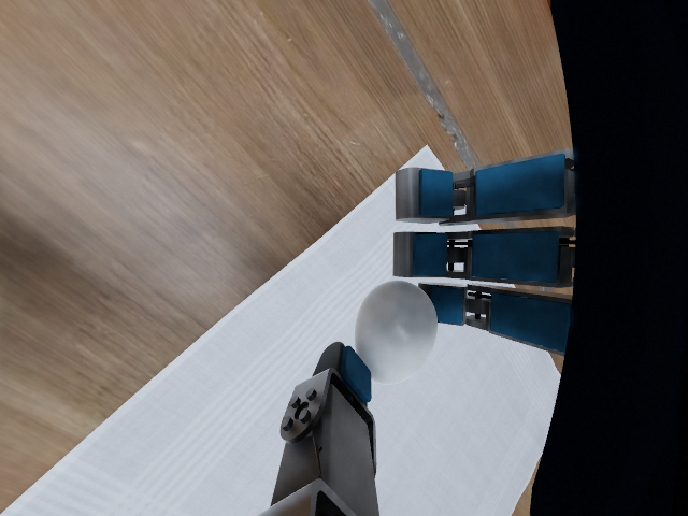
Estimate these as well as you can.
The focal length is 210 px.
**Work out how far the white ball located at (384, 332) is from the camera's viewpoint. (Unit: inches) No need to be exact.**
That's 4 inches.

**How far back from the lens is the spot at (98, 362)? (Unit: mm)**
Around 114 millimetres.

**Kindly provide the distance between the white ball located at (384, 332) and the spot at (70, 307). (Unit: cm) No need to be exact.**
Approximately 17 centimetres.

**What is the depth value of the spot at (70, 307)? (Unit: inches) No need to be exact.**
It's about 4 inches away.

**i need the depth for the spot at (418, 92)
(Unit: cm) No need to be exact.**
Close to 20 centimetres.

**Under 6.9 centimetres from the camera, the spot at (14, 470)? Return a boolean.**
False

